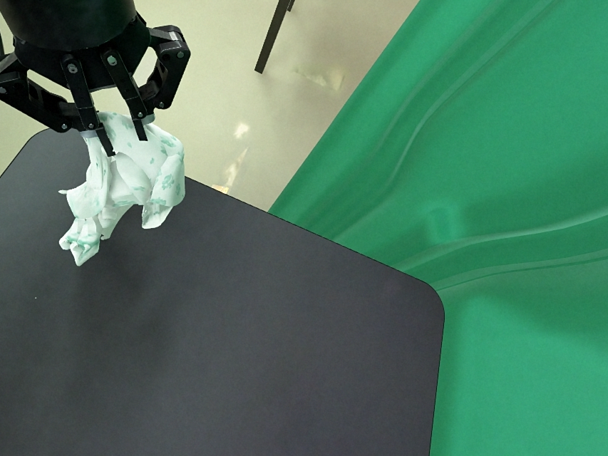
### Determine the distance from the white cloth near x=118, y=177 to the point at x=76, y=301. (Unit: mm) Digits only.
217

### Distance from camera: which is greater, the point at x=440, y=333 or the white cloth near x=118, y=177?
point at x=440, y=333

### Depth of the point at x=76, y=301 from the viewer (mm)? Digits only.
469

### Okay, the point at x=196, y=378 versus the point at x=141, y=176: which one's closer to the camera?
point at x=141, y=176

